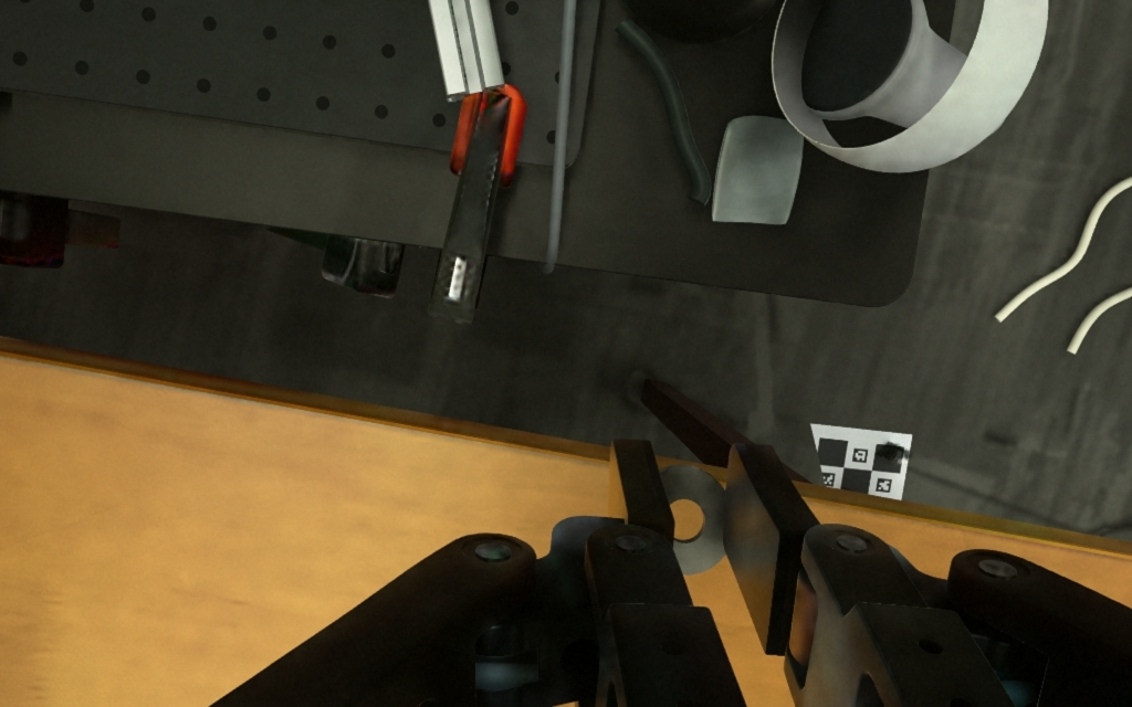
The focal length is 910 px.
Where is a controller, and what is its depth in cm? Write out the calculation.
Location: (888, 44)
Edge pixels: (773, 86), (1026, 86)
Apparent size = 1026 − 773 = 253 px
Physical size ≈ 8.8 cm
Distance from the camera = focal length × physical size / apparent size = 910 × 8.8 / 253 = 31.7 cm
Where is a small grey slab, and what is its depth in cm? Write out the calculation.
Location: (743, 172)
Edge pixels: (751, 221), (766, 116)
Apparent size = √((766 − 751)² + (221 − 116)²) = 106 px
Physical size ≈ 5.1 cm
Distance from the camera = focal length × physical size / apparent size = 910 × 5.1 / 106 = 43.8 cm
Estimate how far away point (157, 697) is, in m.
0.29
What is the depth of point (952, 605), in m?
0.12
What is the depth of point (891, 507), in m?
0.31
